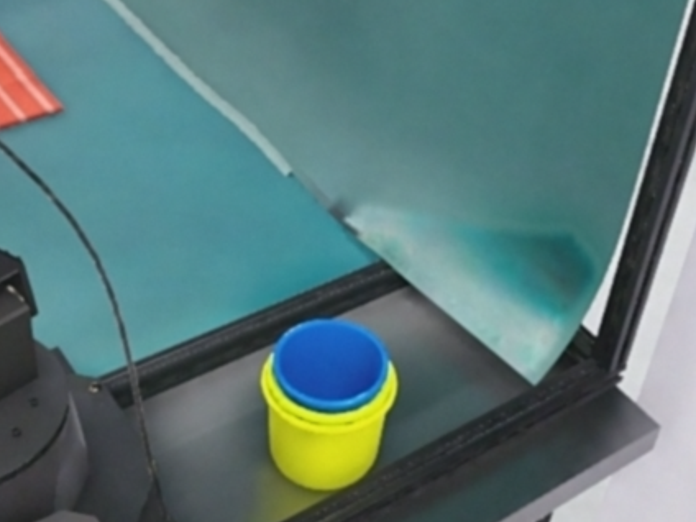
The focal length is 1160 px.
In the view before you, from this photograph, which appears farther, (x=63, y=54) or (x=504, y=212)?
(x=63, y=54)

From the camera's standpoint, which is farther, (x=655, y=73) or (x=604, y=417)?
(x=604, y=417)

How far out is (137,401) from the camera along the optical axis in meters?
0.622

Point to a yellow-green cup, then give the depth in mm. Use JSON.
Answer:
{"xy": [338, 462], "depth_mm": 737}

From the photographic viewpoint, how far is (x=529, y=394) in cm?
80.4

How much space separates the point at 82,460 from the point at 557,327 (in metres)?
0.328

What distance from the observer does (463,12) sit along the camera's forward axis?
80.8 centimetres

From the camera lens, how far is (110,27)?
1159 millimetres

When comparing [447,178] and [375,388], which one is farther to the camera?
[447,178]

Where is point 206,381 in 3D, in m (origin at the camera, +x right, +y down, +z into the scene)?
(-0.099, 0.084, 0.822)

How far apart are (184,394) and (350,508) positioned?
0.511ft

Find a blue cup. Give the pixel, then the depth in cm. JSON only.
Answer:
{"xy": [302, 357], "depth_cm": 76.2}

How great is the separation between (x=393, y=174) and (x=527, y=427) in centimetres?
23.6

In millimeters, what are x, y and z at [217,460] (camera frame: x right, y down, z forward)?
(-85, 131, 771)

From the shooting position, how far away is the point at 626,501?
0.959m

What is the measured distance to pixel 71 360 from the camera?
32.56 inches

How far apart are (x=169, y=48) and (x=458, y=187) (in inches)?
15.82

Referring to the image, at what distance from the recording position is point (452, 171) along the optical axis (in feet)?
2.839

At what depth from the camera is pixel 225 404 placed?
807mm
